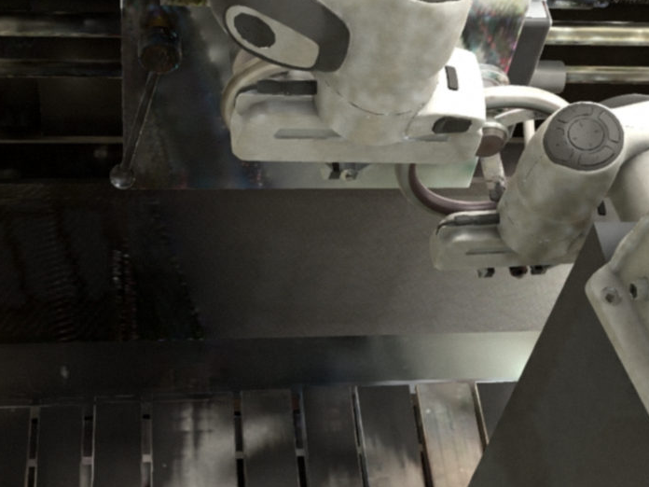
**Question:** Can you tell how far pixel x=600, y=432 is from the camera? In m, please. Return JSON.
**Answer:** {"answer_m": 0.96}

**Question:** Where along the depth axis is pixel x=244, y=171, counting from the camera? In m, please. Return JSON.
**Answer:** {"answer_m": 1.43}

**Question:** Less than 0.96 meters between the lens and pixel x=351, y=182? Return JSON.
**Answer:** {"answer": false}

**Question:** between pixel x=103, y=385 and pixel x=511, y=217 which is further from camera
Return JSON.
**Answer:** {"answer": "pixel x=103, y=385"}

